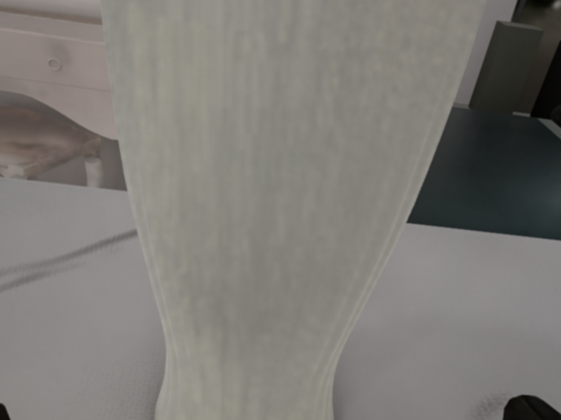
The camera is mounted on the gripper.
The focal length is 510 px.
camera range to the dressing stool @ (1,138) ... 126.2 cm.
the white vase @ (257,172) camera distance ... 10.8 cm.
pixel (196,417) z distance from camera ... 17.9 cm.
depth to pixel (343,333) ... 15.9 cm.
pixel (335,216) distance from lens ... 11.7 cm.
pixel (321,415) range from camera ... 19.4 cm.
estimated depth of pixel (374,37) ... 9.4 cm.
